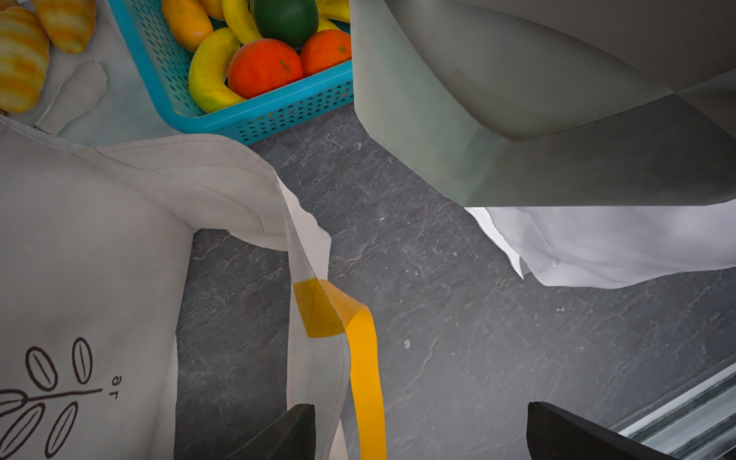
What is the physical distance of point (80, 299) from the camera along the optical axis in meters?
0.239

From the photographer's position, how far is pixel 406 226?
1.227ft

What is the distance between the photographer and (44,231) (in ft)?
0.697

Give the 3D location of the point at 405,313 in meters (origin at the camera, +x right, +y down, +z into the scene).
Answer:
(0.038, 0.084, 0.349)

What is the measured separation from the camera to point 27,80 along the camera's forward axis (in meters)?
0.361

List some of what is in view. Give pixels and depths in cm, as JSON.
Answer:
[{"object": "striped bread", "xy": [18, 64], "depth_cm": 35.4}, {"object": "orange mango", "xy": [183, 23], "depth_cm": 37.0}]

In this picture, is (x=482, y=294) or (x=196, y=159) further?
(x=482, y=294)

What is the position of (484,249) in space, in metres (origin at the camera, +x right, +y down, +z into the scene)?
(0.126, 0.021, 0.373)

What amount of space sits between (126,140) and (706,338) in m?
0.654

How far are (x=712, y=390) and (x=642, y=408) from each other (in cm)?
9.1

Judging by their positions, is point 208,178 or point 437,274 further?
point 437,274

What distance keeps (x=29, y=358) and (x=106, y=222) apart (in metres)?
0.097

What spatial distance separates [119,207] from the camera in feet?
0.857

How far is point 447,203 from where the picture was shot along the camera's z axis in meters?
0.384

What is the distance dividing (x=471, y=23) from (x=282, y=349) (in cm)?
34.7

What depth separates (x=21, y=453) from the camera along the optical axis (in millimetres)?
197

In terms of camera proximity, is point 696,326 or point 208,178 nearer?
point 208,178

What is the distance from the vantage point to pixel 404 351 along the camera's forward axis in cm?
33.9
